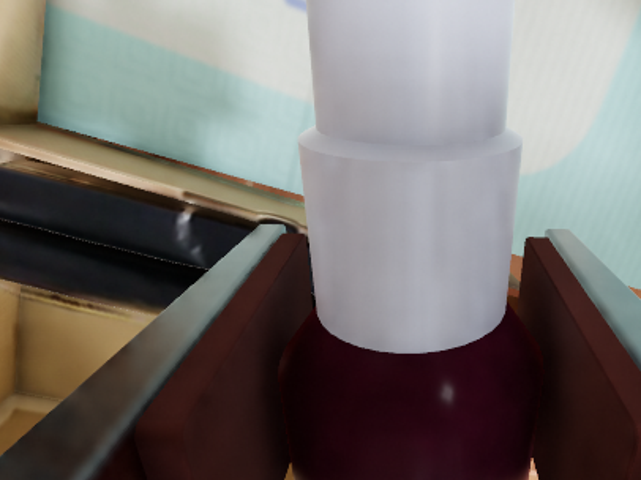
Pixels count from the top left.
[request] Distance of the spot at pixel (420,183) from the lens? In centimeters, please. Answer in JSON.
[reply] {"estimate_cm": 3.9}
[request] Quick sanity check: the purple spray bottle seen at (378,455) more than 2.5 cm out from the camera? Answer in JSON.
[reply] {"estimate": true}
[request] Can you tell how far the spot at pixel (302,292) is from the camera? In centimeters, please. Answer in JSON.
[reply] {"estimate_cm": 7.0}
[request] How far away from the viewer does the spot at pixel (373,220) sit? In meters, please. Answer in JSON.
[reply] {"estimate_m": 0.042}
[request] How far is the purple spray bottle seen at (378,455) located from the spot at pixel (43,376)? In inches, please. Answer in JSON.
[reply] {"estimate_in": 12.6}
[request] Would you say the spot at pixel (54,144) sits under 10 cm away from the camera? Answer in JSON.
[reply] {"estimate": false}
